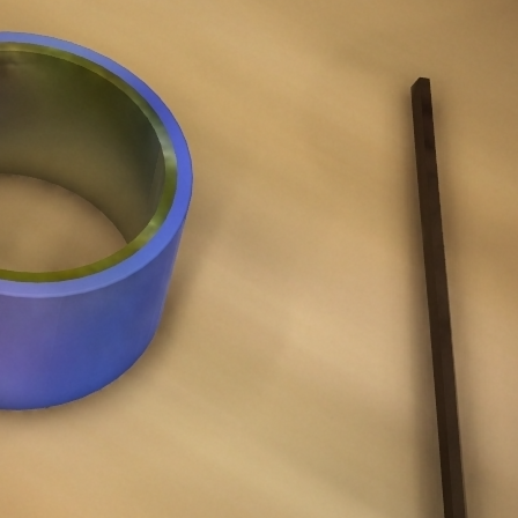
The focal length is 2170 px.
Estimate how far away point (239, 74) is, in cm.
63.0
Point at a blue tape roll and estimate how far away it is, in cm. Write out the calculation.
Location: (97, 315)
Endpoints: (6, 409), (28, 33)
Size in pixels = √((28 − 6)² + (409 − 33)²) = 377 px
True size ≈ 9.6 cm
Distance = focal length × true size ÷ size in pixels = 2170 × 9.6 ÷ 377 = 55.3 cm
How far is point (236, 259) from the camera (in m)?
0.59
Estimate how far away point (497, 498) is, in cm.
55.4
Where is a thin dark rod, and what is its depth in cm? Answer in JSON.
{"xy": [444, 372], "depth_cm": 56.1}
